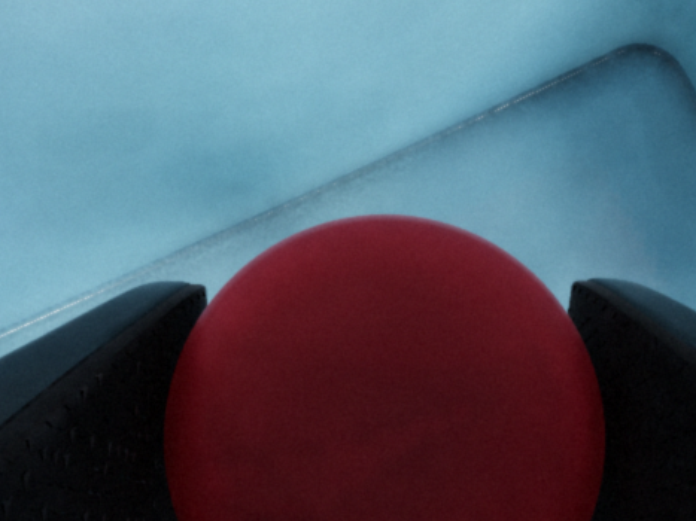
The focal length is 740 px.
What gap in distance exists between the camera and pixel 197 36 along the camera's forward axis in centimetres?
9.9

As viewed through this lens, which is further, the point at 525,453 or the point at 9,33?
the point at 9,33

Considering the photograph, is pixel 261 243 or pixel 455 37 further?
pixel 261 243

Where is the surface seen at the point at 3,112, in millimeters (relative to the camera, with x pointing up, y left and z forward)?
(19, 44, 97)

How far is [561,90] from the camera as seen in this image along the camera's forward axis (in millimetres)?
166

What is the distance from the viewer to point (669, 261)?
15.6 centimetres

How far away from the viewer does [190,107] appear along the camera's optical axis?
0.374ft

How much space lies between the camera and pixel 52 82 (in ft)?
0.313

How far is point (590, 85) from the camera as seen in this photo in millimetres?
166

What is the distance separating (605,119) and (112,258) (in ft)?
0.366

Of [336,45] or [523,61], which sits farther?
[523,61]

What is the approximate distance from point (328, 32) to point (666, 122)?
0.298 ft

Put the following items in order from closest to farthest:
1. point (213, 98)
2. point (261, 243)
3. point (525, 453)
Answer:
point (525, 453) < point (213, 98) < point (261, 243)

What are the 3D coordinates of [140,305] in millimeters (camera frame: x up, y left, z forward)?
(-4, 18, 66)

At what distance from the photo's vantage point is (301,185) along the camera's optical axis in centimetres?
16.1

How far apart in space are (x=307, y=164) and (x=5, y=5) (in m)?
0.077

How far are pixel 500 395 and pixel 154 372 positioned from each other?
0.029 meters

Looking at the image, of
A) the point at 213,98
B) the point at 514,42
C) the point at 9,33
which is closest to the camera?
the point at 9,33

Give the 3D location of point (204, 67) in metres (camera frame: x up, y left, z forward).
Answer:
(0.027, 0.020, 0.106)

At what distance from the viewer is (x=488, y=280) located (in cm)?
6.2

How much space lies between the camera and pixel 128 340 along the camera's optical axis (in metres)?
0.059

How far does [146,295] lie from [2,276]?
0.085 meters

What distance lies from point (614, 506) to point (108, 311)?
47mm
